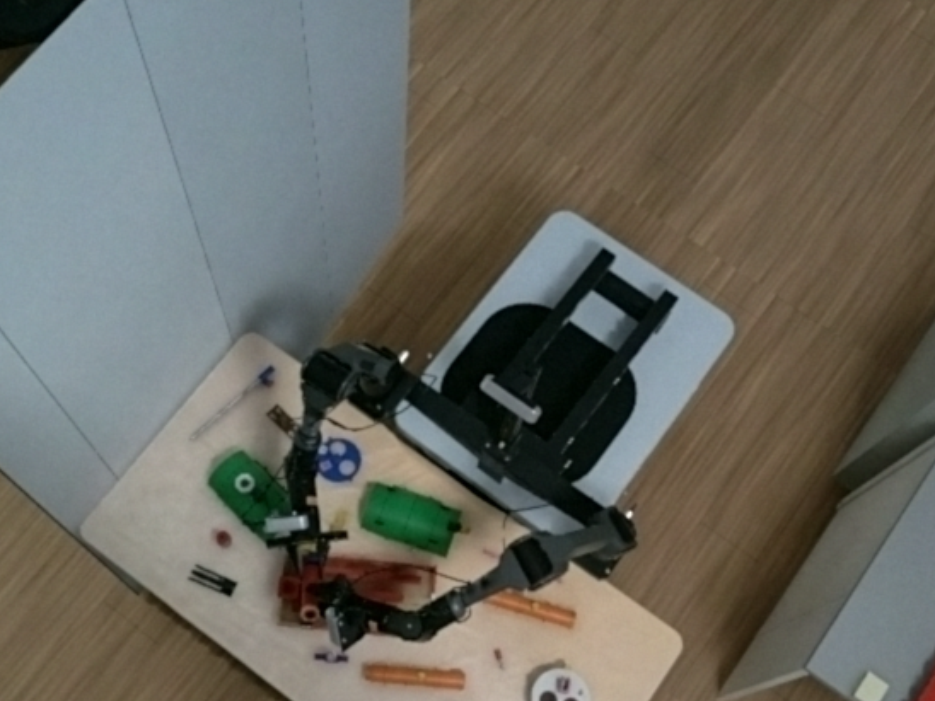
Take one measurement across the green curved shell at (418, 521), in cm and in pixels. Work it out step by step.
Real size: about 20.0 cm
Edges: (367, 504), (455, 533)
Size in pixels = sqrt((455 - 367)^2 + (533 - 504)^2) = 93 px
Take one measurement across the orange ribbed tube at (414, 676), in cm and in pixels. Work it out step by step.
Real size: about 20.7 cm
Edges: (365, 672), (465, 681)
Size in pixels = sqrt((465 - 365)^2 + (681 - 672)^2) = 100 px
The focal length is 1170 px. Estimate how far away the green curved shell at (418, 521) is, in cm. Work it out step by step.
Distance = focal length * real size / size in pixels = 1170 * 20.0 / 93 = 251.6 cm
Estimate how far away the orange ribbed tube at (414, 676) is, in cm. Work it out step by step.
Distance = focal length * real size / size in pixels = 1170 * 20.7 / 100 = 242.2 cm
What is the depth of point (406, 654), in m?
2.481
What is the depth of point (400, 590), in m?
2.495
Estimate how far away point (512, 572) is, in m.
2.148
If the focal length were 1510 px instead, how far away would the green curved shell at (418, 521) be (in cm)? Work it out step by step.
Distance = focal length * real size / size in pixels = 1510 * 20.0 / 93 = 324.7 cm
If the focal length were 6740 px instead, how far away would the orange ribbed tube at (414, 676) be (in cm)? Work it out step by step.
Distance = focal length * real size / size in pixels = 6740 * 20.7 / 100 = 1395.2 cm
